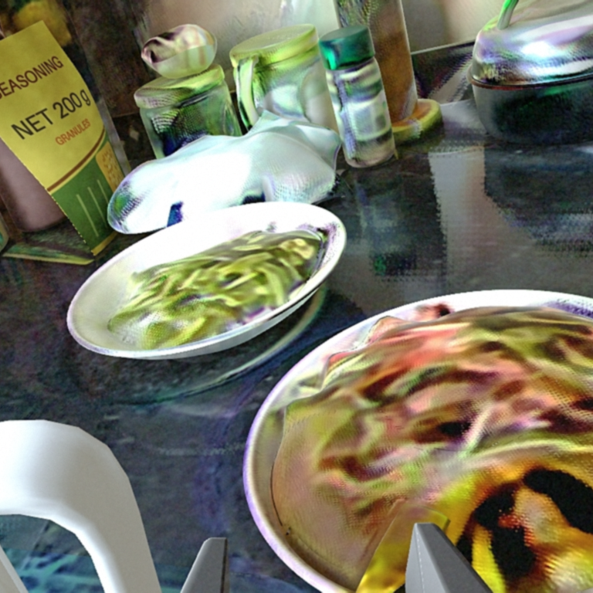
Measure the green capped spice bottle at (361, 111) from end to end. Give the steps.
Actual span ≈ 8.0 cm
Edge pixels: (351, 68), (374, 165)
Apparent span = √((374 - 351)² + (165 - 68)²) = 100 px
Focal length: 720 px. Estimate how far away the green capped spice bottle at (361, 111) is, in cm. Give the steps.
Depth = focal length · actual span / apparent span = 720 · 8.0 / 100 = 57.6 cm
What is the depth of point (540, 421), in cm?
24.0
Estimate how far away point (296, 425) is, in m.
0.285
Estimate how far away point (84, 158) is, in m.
0.622
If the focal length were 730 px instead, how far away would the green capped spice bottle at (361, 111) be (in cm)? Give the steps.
Depth = focal length · actual span / apparent span = 730 · 8.0 / 100 = 58.4 cm
